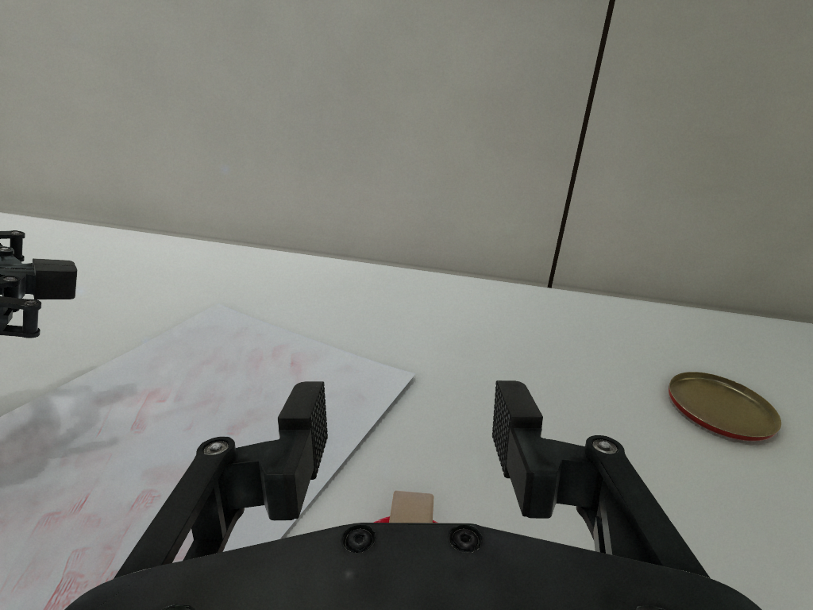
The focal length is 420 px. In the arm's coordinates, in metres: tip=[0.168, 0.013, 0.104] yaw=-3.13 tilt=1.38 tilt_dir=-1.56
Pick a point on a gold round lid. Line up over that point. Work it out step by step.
Gold round lid: pixel (699, 391)
Going straight down, the gripper lands at: (402, 574)
Gap right in the image ~ 0.223 m
Gap up in the image ~ 0.159 m
Image right, in the arm's axes = (cos(yaw), sin(yaw)) = (cos(-3.13), sin(-3.13)) = (-1.000, -0.012)
Image up, in the arm's axes = (-sin(yaw), cos(yaw)) = (0.012, -1.000)
Move = gap right * image right + gap up * image up = 0.223 * (-1.000, -0.012) + 0.159 * (0.012, -1.000) = (-0.221, -0.162) m
New position = tip + move = (0.168, 0.013) + (-0.221, -0.162) = (-0.053, -0.149) m
Distance to move = sqrt((-0.221)**2 + (-0.162)**2) = 0.274 m
Lined up to begin with (within 0.02 m)? 0.274 >= 0.02, so no
